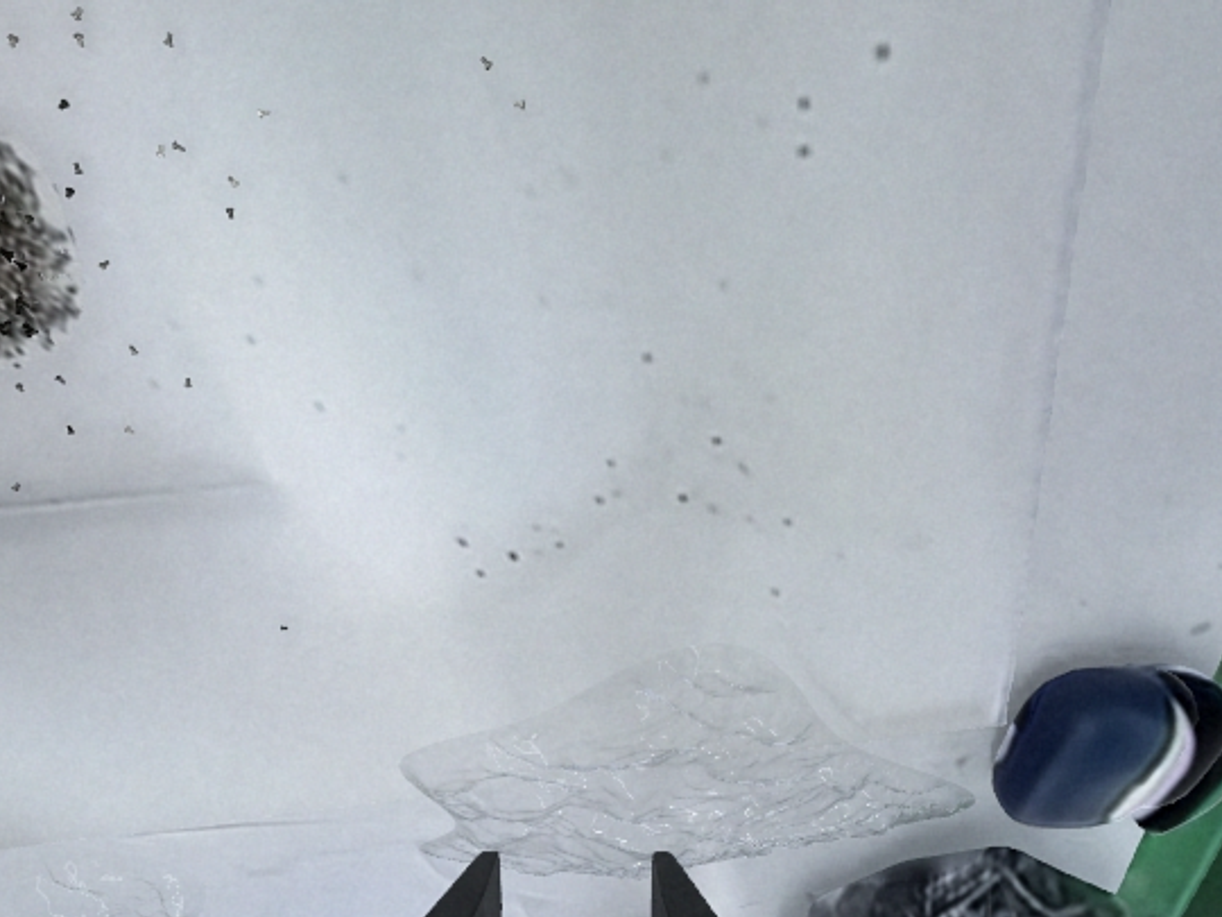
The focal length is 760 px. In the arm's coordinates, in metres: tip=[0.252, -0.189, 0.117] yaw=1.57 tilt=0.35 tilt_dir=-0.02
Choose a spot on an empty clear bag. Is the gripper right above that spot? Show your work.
Empty clear bag: pixel (546, 784)
Going straight down, the gripper lands at: (584, 597)
Offset right in the image ~ -0.010 m
Offset up in the image ~ -0.054 m
Image right, in the arm's axes = (cos(yaw), sin(yaw)) = (cos(1.57), sin(1.57)) = (0.001, 1.000)
Image up, in the arm's axes = (-sin(yaw), cos(yaw)) = (-1.000, 0.001)
Move = offset right * image right + offset up * image up = -0.010 * (0.001, 1.000) + (-0.054) * (-1.000, 0.001) = (0.054, -0.010) m
Target = tip + move = (0.252, -0.189) + (0.054, -0.010) = (0.306, -0.199) m
Length of the move = sqrt(0.054**2 + (-0.010)**2) = 0.055 m
Lined up (within 0.02 m)? 0.055 >= 0.02, so no
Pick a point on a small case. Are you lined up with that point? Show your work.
Small case: pixel (1141, 723)
Going straight down, the gripper lands at: (584, 597)
Offset right in the image ~ 0.150 m
Offset up in the image ~ -0.046 m
Image right, in the arm's axes = (cos(yaw), sin(yaw)) = (cos(1.57), sin(1.57)) = (0.001, 1.000)
Image up, in the arm's axes = (-sin(yaw), cos(yaw)) = (-1.000, 0.001)
Move = offset right * image right + offset up * image up = 0.150 * (0.001, 1.000) + (-0.046) * (-1.000, 0.001) = (0.046, 0.150) m
Target = tip + move = (0.252, -0.189) + (0.046, 0.150) = (0.298, -0.039) m
Length of the move = sqrt(0.046**2 + 0.150**2) = 0.157 m
Lined up (within 0.02 m)? 0.157 >= 0.02, so no
